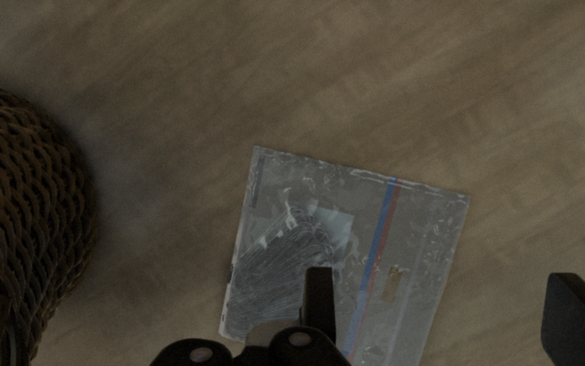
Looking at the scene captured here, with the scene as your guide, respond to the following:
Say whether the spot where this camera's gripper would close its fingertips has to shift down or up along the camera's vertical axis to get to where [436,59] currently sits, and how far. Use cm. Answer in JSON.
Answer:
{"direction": "up", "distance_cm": 8.1}

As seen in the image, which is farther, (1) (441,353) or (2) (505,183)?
(1) (441,353)

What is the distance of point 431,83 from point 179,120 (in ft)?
0.37

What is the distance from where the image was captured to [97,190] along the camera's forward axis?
284mm

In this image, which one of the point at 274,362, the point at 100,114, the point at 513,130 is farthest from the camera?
the point at 100,114

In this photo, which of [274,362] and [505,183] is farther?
[505,183]

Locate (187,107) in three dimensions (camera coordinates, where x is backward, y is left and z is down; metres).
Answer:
(-0.266, 0.047, -0.034)

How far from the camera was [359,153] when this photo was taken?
263 mm

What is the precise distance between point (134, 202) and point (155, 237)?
0.065 ft

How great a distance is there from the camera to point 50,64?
0.27 metres

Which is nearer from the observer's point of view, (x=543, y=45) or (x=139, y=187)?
(x=543, y=45)

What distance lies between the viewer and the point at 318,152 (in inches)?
10.45

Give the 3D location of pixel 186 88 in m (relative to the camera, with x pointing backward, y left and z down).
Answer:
(-0.264, 0.047, -0.042)

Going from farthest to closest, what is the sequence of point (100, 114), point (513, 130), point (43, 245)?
point (100, 114)
point (513, 130)
point (43, 245)

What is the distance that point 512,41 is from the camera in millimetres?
241

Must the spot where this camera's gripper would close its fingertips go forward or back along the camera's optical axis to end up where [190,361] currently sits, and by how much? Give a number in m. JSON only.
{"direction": "back", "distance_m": 0.056}

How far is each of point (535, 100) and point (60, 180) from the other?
0.20 m

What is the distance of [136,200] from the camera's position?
28.3 centimetres

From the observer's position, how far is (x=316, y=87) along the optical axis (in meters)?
0.26

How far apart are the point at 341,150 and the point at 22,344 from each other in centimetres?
14.7

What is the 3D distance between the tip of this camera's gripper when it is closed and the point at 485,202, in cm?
11.2

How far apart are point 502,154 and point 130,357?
211 millimetres

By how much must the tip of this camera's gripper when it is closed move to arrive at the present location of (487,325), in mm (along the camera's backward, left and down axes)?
(-118, -54, 37)

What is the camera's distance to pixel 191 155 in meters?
0.27

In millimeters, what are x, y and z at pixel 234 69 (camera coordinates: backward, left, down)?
(-258, 25, -49)

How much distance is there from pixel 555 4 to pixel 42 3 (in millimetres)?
214

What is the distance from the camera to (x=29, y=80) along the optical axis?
27.1 centimetres
